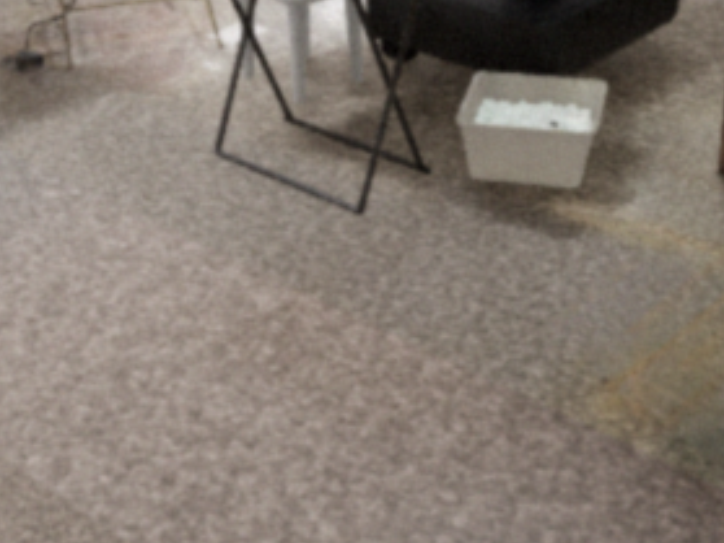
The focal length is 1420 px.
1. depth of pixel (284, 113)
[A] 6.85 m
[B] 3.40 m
B
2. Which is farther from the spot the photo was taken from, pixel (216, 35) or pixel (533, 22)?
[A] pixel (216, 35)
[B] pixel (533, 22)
A
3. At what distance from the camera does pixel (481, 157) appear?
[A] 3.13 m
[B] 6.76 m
A
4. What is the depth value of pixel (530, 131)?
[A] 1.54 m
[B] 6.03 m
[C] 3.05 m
C
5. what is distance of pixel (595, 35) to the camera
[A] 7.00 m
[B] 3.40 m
B
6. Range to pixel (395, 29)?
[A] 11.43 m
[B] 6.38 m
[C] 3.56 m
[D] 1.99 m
C
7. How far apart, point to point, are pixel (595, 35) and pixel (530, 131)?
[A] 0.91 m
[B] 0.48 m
B
